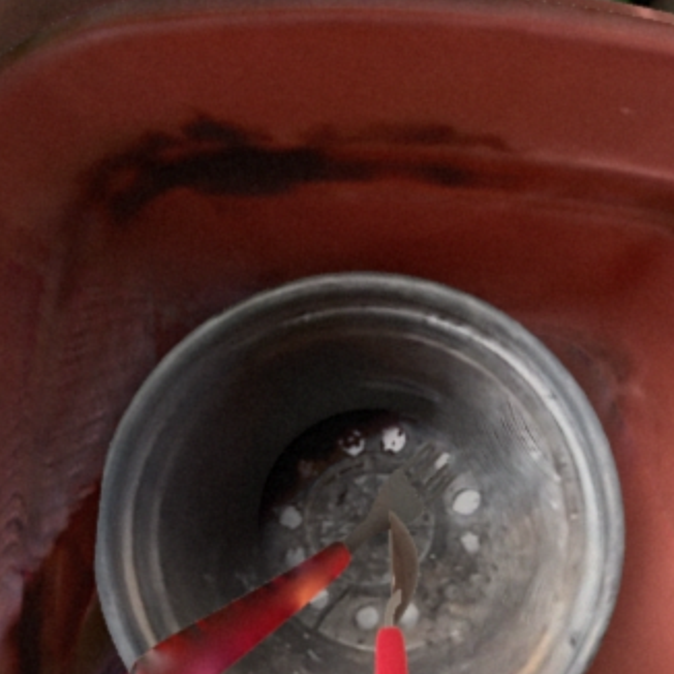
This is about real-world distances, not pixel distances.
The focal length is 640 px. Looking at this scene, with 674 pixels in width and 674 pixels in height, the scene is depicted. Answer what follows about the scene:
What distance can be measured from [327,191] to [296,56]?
0.049 meters

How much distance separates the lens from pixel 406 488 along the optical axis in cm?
24.8

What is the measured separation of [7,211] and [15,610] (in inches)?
3.91

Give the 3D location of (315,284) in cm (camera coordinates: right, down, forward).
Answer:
(-0.6, -1.5, 18.0)

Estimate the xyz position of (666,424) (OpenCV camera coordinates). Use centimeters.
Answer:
(10.1, 2.6, 17.5)

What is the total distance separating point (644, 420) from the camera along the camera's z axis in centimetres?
18.9

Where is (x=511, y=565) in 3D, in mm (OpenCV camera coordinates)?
(64, 84, 217)

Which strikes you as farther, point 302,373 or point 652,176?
point 302,373

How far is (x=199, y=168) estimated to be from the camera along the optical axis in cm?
16.1

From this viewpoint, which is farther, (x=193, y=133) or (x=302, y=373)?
(x=302, y=373)

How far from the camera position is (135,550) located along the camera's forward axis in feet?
0.595

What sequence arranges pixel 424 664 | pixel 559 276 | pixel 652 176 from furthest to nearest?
pixel 424 664 > pixel 559 276 > pixel 652 176

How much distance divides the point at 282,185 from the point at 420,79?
0.054 metres

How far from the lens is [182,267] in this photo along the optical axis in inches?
7.90

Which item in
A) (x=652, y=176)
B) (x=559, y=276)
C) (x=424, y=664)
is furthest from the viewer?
(x=424, y=664)

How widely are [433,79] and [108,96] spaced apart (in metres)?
0.072

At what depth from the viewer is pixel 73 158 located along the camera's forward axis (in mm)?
144

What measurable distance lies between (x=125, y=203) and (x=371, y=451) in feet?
0.530

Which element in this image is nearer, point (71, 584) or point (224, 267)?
point (71, 584)

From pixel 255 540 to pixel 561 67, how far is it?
22.6 centimetres

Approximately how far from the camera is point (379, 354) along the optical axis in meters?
0.215

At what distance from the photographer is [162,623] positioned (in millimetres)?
178

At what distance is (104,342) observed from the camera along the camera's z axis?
0.574ft
